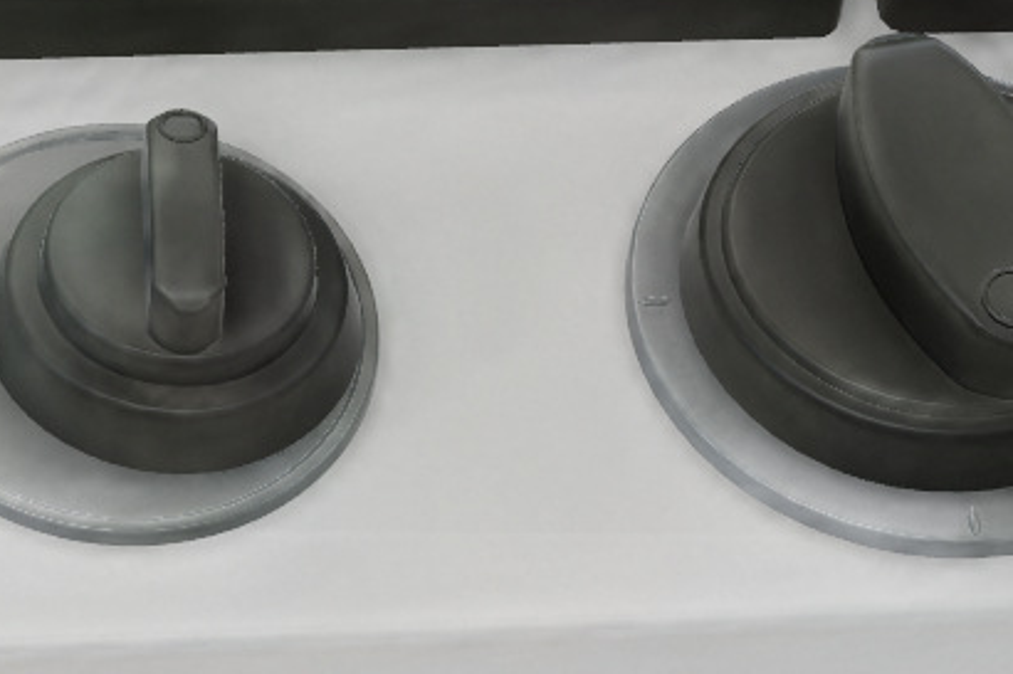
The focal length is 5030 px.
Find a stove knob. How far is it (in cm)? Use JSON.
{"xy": [245, 337], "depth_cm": 47.3}
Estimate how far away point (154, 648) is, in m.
0.468
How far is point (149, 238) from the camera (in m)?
0.471
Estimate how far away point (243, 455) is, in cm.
47.7
